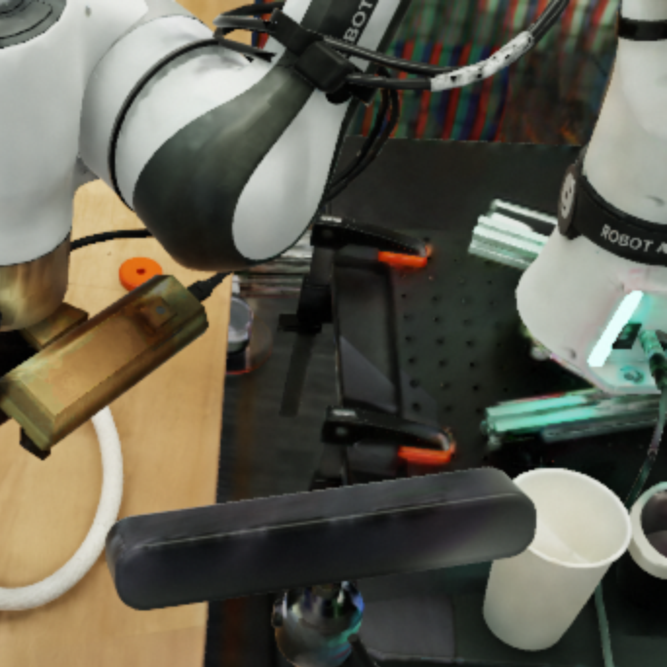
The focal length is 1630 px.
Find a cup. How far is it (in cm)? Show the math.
Position in the image: (521, 591)
Endpoints: (536, 649), (581, 473)
Span in the image = sqrt((581 - 536)^2 + (649 - 473)^2) = 182 px
True span: about 13.0 cm
Distance from the camera = focal length * true span / span in the image = 1630 * 13.0 / 182 = 116.4 cm
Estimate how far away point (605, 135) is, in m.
1.178
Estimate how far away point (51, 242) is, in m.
0.846
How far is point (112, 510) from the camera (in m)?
1.188
